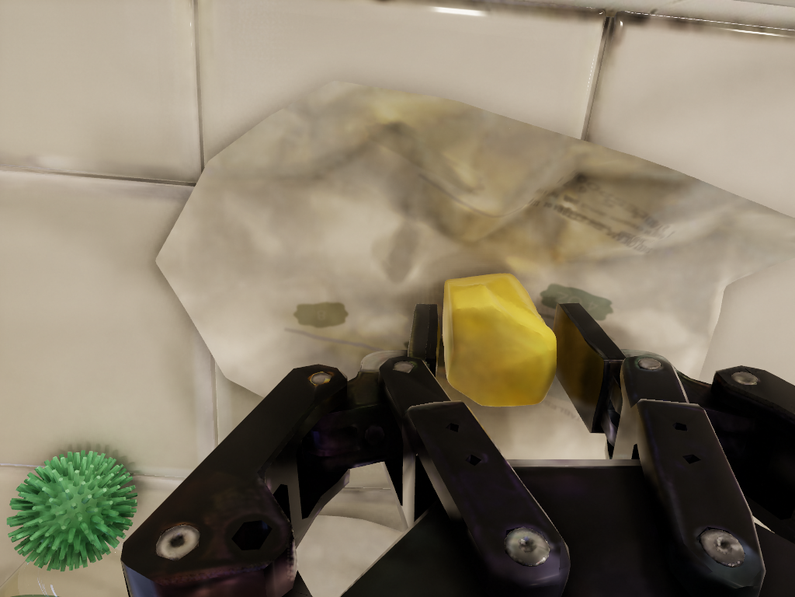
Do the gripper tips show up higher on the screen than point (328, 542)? Yes.
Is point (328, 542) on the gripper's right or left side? Left.
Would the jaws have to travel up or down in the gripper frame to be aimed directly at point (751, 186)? Up.
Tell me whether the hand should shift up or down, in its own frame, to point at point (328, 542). Down.
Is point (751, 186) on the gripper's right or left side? Right.
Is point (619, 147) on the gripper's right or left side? Right.
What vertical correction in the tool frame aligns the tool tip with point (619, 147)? Up 2.1in.
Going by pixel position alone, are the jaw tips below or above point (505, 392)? Above.
